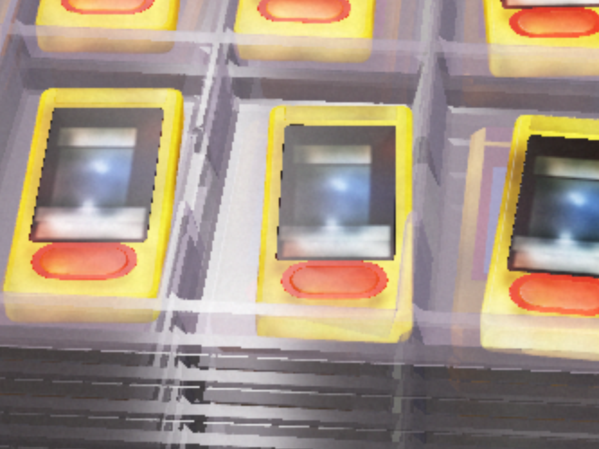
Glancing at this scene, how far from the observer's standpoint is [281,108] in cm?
103.1

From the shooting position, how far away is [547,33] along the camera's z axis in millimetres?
1065

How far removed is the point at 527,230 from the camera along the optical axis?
3.173ft

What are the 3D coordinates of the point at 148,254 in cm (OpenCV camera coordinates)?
(-5.7, 1.1, 96.4)

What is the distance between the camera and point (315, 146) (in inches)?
39.80

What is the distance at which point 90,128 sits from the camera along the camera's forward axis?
102.4cm

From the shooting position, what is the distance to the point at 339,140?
1.013 meters

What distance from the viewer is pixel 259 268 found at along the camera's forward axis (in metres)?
0.956

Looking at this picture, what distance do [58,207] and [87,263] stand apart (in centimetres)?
3.7

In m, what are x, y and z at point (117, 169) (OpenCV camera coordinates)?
(-0.071, -0.022, 1.003)

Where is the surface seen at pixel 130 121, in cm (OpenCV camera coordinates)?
(-6.8, -4.2, 102.7)

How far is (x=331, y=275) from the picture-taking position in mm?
950

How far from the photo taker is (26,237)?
3.193ft
